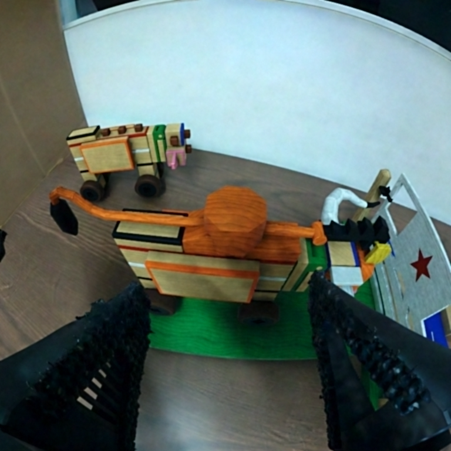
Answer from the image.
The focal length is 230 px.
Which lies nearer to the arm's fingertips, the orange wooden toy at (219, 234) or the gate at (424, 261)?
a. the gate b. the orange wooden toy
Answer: b. the orange wooden toy
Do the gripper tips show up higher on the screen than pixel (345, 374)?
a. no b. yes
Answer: b. yes
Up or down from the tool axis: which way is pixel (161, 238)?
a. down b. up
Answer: a. down
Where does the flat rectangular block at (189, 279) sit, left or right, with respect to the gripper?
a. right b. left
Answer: b. left
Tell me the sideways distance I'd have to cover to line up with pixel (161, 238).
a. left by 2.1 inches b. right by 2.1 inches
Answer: a. left by 2.1 inches
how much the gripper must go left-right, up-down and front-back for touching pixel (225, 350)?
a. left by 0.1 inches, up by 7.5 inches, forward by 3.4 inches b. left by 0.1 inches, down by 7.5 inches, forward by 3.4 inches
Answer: b. left by 0.1 inches, down by 7.5 inches, forward by 3.4 inches
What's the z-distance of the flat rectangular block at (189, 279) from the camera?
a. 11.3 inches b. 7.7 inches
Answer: b. 7.7 inches
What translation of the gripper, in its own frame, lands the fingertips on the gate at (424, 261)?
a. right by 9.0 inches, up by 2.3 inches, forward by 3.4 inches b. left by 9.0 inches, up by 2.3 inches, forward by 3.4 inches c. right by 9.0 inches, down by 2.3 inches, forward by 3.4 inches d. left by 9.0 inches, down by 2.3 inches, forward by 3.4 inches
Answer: c. right by 9.0 inches, down by 2.3 inches, forward by 3.4 inches
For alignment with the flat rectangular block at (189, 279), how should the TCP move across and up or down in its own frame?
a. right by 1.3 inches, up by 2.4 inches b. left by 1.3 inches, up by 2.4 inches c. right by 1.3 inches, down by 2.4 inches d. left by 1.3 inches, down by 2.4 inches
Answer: d. left by 1.3 inches, down by 2.4 inches
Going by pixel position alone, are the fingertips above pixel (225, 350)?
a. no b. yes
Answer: b. yes
